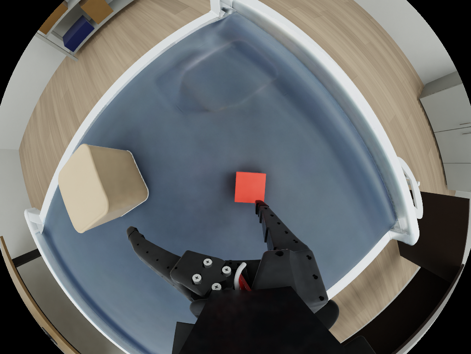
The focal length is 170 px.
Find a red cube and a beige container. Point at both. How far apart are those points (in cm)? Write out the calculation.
Red cube: at (246, 191), depth ≈ 16.5 cm
Beige container: at (110, 175), depth ≈ 13.4 cm
Offset in the image plane ≈ 13.4 cm
Depth offset = 16.5 - 13.4 = 3.1 cm
Distance = sqrt(offset in the image plane^2 + depth offset^2) = sqrt(13.4^2 + 3.1^2) = 13.8 cm
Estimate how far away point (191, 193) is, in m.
0.196
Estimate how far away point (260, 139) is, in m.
0.192
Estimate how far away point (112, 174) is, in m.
0.138
